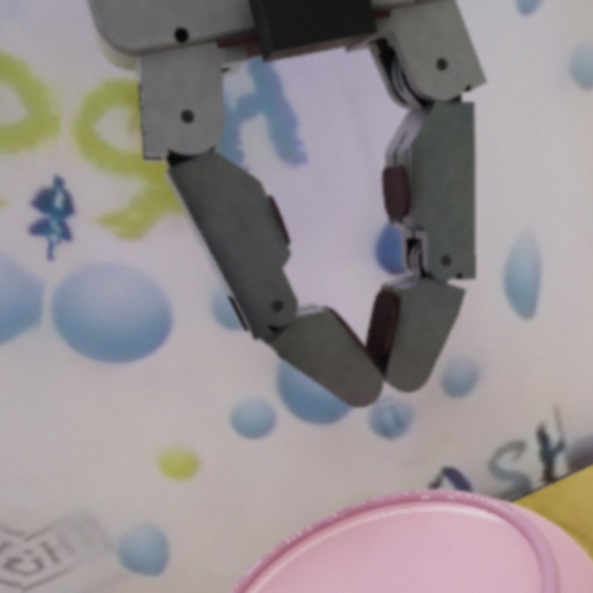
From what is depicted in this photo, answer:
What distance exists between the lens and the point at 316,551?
1.074ft

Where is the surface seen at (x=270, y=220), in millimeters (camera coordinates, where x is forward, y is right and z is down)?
(352, -9, -29)

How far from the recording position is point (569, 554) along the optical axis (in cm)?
27.6

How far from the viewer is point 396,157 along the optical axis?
0.376 metres

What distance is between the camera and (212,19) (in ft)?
1.114

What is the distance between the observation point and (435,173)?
36.4 centimetres

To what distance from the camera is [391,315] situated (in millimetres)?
369

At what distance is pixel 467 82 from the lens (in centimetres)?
36.4

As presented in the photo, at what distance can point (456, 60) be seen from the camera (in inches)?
14.26

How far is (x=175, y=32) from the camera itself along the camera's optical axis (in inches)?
13.28

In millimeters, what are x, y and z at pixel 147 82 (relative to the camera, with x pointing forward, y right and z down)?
(339, -54, -78)
